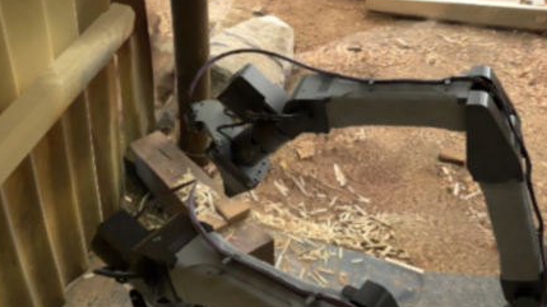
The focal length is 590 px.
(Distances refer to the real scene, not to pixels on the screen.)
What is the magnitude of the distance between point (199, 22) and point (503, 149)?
0.588 meters

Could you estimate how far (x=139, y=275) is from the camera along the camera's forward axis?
578 millimetres

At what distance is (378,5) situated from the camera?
2217mm

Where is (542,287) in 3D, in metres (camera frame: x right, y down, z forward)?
(0.390, 0.194, 0.864)

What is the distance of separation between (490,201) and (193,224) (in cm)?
42.6

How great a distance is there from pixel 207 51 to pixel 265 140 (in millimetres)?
338

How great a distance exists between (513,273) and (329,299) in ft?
1.607

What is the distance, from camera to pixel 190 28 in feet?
3.510

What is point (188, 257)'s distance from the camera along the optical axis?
56.6 cm

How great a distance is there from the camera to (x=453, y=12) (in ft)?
7.107

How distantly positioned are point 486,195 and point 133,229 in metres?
0.467

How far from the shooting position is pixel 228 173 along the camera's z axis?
0.934 metres

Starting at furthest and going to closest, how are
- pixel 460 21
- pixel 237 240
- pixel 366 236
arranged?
1. pixel 460 21
2. pixel 366 236
3. pixel 237 240

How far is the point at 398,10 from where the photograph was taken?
2211 millimetres

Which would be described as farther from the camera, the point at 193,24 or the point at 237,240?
the point at 193,24

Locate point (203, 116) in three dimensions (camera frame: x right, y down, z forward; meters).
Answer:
(-0.108, -0.057, 0.901)

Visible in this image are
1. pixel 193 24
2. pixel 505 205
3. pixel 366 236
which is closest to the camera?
pixel 505 205

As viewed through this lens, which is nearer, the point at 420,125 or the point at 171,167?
the point at 420,125

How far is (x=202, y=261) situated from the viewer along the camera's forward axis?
558mm

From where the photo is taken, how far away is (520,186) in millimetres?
770

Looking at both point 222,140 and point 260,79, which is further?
point 222,140

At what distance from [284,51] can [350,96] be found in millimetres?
926

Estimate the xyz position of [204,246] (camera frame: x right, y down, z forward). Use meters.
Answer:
(-0.068, 0.092, 0.576)
